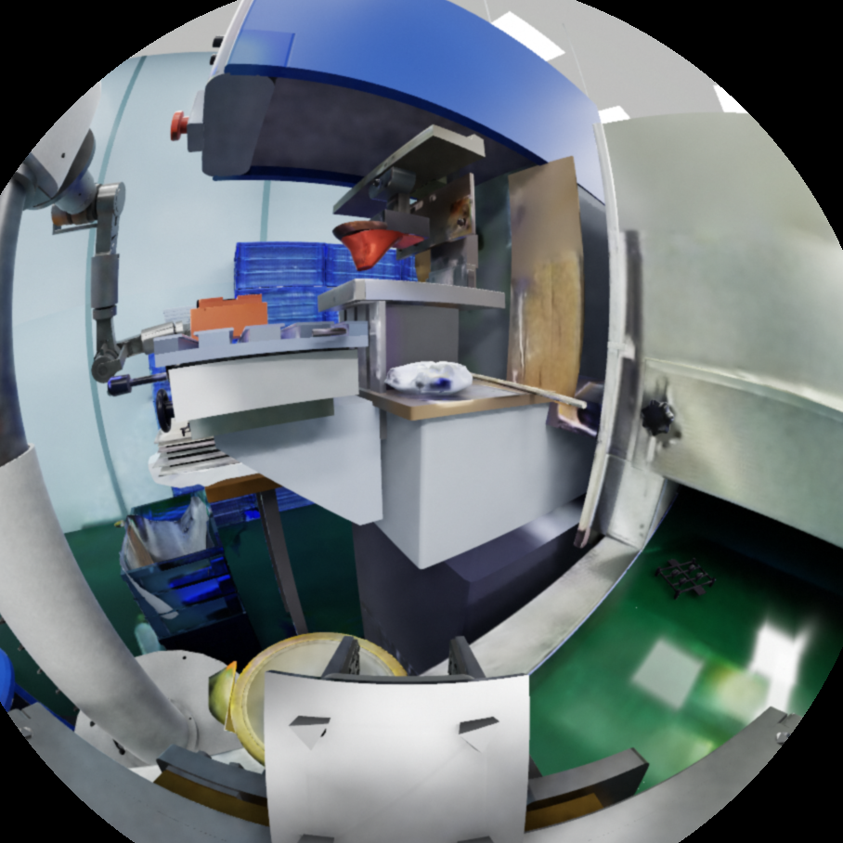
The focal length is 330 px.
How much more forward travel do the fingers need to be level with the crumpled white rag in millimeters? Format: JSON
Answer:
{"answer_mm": 165}
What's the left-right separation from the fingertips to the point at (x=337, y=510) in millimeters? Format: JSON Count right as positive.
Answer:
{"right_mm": -75}
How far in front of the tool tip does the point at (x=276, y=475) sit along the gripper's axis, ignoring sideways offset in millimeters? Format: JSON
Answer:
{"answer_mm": 176}
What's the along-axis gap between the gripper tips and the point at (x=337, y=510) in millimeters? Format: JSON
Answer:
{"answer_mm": 228}
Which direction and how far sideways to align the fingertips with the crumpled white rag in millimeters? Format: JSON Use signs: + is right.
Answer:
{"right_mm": 31}
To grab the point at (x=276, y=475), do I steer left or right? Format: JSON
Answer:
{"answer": "left"}
